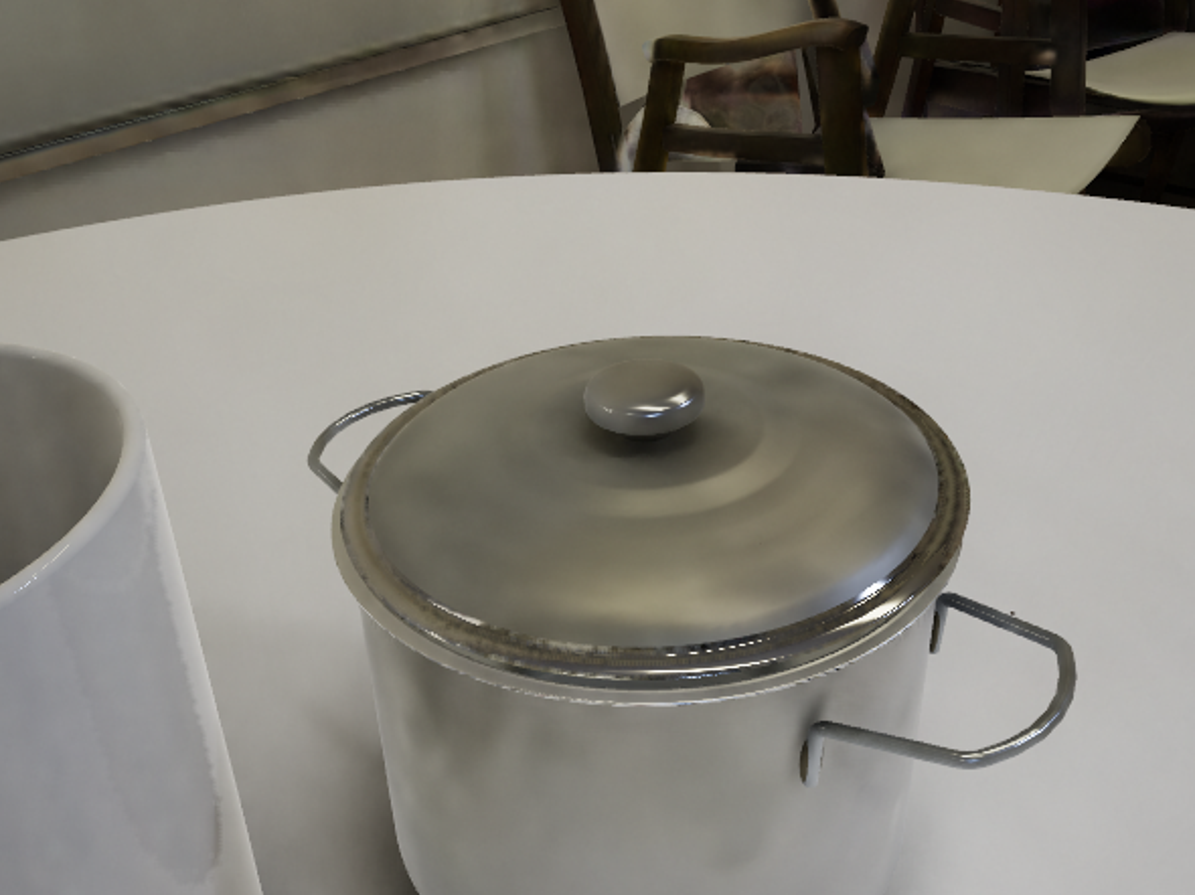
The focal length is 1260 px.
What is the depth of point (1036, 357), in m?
0.37
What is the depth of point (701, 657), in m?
0.16
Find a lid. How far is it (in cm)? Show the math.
Position in the image: (827, 480)
Endpoints: (340, 508), (969, 508)
Size in the image = 969 − 340 = 629 px
Physical size ≈ 9.2 cm
Depth = focal length × physical size / size in the image = 1260 × 9.2 / 629 = 18.4 cm
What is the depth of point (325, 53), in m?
1.38
